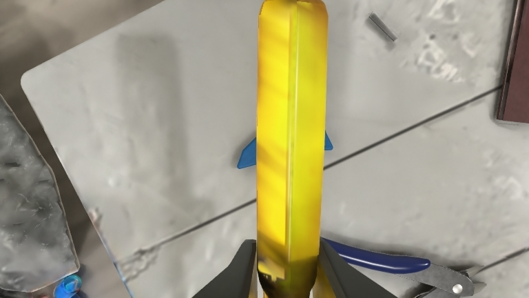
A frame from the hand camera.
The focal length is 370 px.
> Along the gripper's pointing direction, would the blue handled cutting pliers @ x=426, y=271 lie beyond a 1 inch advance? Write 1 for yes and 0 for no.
1
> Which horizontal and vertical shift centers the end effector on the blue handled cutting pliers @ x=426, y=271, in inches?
right: 3.2, down: 0.9
